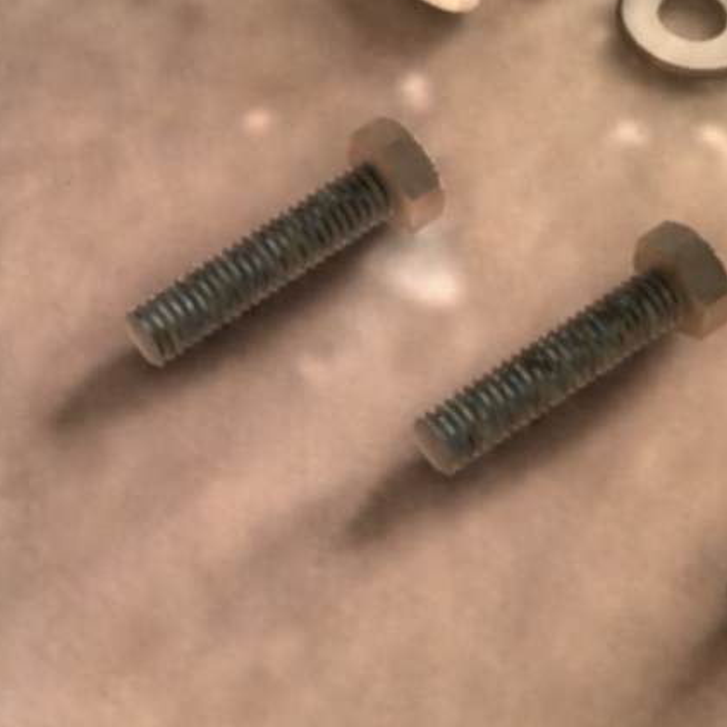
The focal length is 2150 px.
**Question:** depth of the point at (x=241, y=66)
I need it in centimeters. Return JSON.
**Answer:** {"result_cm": 32}

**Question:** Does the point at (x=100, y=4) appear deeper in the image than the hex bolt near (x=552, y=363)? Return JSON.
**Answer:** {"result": true}

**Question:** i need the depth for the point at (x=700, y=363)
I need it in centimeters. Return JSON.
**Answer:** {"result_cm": 30}

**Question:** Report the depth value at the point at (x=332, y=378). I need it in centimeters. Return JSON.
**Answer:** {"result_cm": 29}

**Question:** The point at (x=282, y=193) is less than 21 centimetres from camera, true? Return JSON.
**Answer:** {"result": false}

